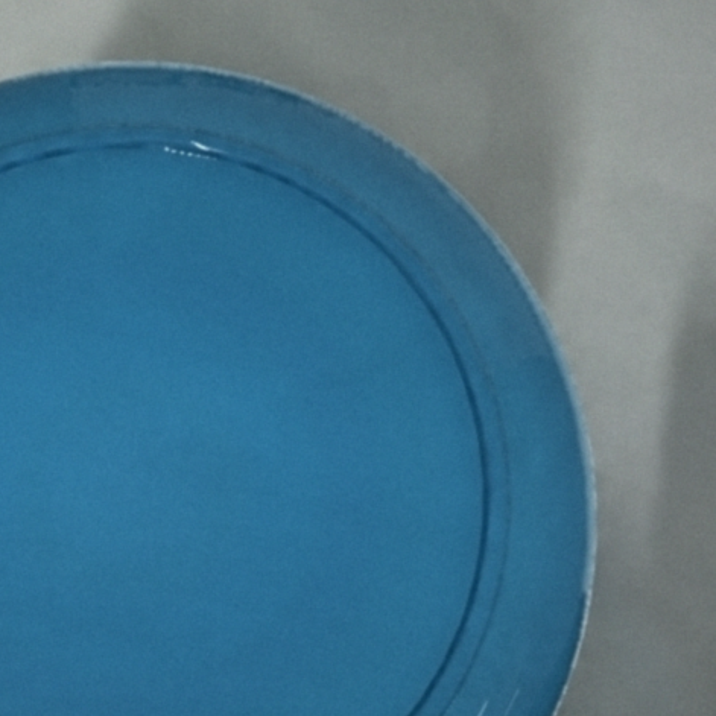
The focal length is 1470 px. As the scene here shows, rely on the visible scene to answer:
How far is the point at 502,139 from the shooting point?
18.4 cm

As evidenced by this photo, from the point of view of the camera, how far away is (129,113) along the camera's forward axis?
90 mm

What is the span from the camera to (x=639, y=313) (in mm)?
181

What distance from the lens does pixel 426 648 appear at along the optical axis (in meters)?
0.084

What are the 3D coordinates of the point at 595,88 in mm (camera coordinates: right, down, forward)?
(29, -33, 187)

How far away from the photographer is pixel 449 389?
8.8cm

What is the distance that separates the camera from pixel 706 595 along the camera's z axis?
0.569 feet

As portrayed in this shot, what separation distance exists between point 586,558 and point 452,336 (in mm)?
16

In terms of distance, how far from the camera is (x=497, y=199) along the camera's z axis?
0.598ft

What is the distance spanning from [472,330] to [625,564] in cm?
9.2

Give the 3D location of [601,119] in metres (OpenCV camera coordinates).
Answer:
(0.030, -0.030, 0.186)

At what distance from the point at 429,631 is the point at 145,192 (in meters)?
0.031

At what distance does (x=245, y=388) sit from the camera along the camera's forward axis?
86 millimetres
